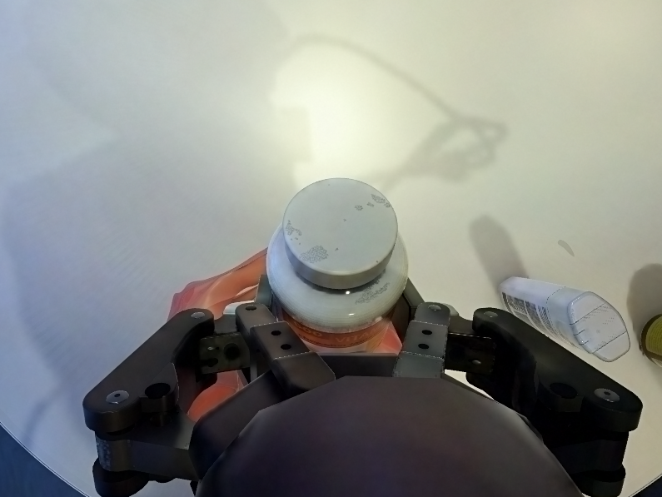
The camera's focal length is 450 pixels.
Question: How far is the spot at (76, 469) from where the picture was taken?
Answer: 41.4cm

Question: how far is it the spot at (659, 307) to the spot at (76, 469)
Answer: 55.6cm

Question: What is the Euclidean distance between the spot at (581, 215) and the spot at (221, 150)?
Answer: 32.9cm

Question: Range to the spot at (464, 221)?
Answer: 41.4cm

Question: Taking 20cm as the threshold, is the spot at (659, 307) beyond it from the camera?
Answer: yes

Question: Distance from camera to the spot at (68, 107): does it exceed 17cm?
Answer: yes

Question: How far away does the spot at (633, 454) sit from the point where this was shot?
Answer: 42.2cm

